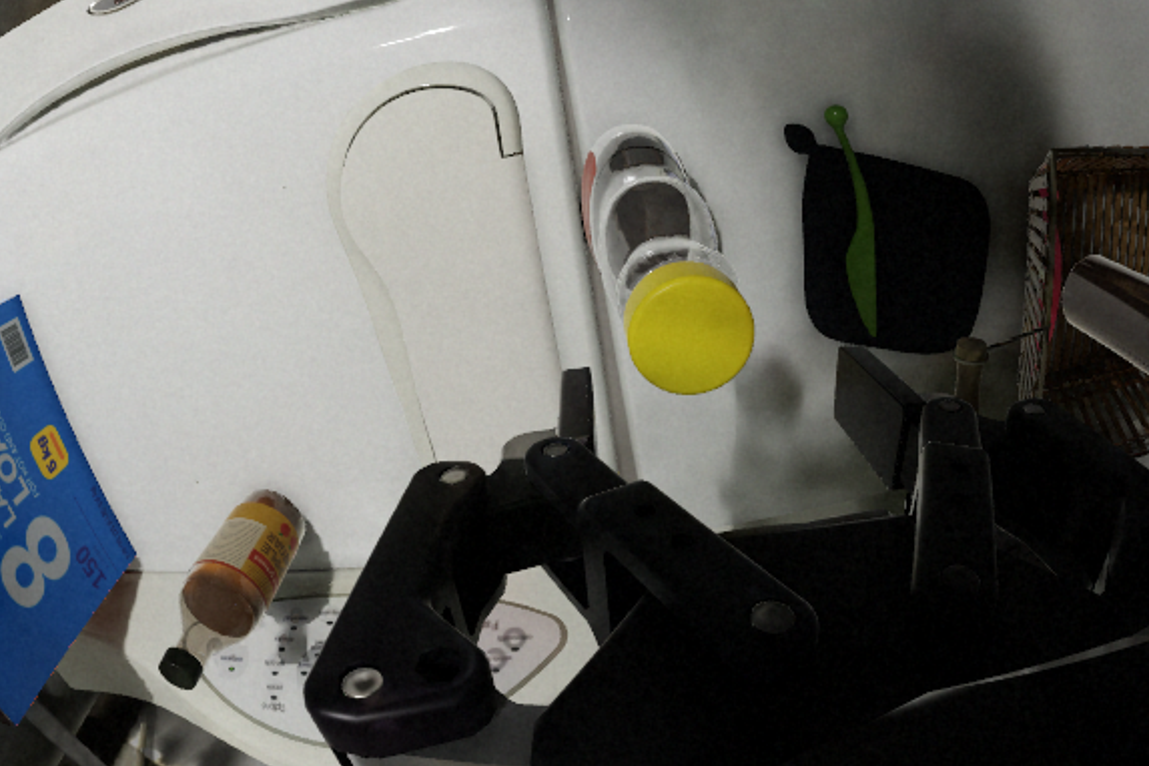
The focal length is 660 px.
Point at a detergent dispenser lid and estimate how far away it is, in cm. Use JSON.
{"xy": [422, 161], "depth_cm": 39.4}
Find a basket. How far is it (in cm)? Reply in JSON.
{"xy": [1075, 167], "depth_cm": 38.5}
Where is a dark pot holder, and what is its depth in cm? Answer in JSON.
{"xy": [943, 279], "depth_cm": 43.1}
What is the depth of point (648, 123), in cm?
40.6
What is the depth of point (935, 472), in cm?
9.2
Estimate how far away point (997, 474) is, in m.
0.114
